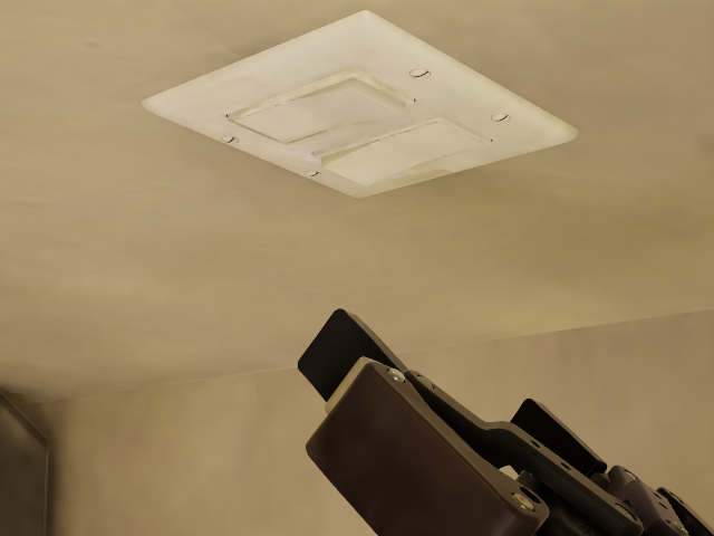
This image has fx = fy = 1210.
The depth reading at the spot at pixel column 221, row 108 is 44.8 cm.
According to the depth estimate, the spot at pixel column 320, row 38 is 39.5 cm from the camera.
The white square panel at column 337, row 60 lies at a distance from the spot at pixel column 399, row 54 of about 2.2 cm.
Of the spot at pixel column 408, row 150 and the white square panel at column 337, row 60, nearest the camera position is the white square panel at column 337, row 60.
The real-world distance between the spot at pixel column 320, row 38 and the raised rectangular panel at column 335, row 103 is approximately 3.9 cm.
